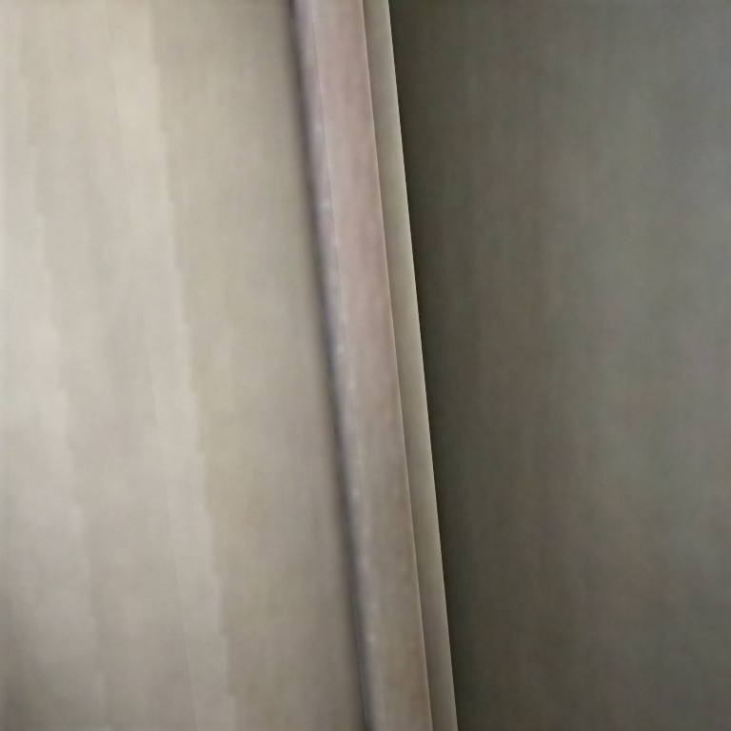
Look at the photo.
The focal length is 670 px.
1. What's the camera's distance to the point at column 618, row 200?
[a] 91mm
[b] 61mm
b
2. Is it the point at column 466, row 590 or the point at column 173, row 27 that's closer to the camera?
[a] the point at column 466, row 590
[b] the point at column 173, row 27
b
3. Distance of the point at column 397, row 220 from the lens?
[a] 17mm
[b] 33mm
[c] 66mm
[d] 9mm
c
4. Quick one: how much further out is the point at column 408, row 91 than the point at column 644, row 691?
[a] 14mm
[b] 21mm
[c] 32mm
c
